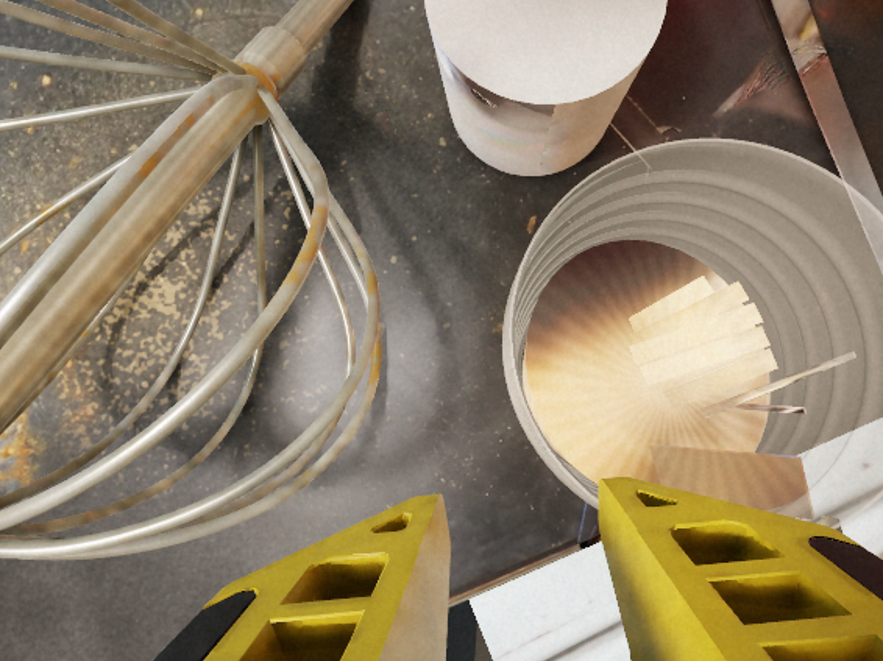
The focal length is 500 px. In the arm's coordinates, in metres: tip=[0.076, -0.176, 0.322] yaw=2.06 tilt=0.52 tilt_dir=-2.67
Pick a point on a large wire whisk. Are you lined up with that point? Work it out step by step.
Large wire whisk: at (64, 323)
Where the gripper would land: (502, 399)
Error right in the image: about -0.180 m
Error up in the image: about 0.061 m
Image right, in the arm's axes = (cos(yaw), sin(yaw)) = (cos(2.06), sin(2.06)) = (-0.470, 0.883)
Image up, in the arm's axes = (-sin(yaw), cos(yaw)) = (-0.883, -0.470)
Move = error right * image right + error up * image up = -0.180 * (-0.470, 0.883) + 0.061 * (-0.883, -0.470) = (0.031, -0.188) m
New position = tip + move = (0.076, -0.176) + (0.031, -0.188) = (0.107, -0.364) m
Distance to move = sqrt(0.031^2 + (-0.188)^2) = 0.191 m
Lined up (within 0.02 m)? 0.191 >= 0.02, so no
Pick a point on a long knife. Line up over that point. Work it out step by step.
Long knife: at (796, 8)
Where the gripper would land: (502, 399)
Error right in the image: about 0.242 m
Error up in the image: about 0.264 m
Image right, in the arm's axes = (cos(yaw), sin(yaw)) = (cos(2.06), sin(2.06)) = (-0.470, 0.883)
Image up, in the arm's axes = (-sin(yaw), cos(yaw)) = (-0.883, -0.470)
Move = error right * image right + error up * image up = 0.242 * (-0.470, 0.883) + 0.264 * (-0.883, -0.470) = (-0.347, 0.090) m
New position = tip + move = (0.076, -0.176) + (-0.347, 0.090) = (-0.271, -0.086) m
Distance to move = sqrt((-0.347)^2 + 0.090^2) = 0.358 m
Lined up already (within 0.02 m)? 0.358 >= 0.02, so no
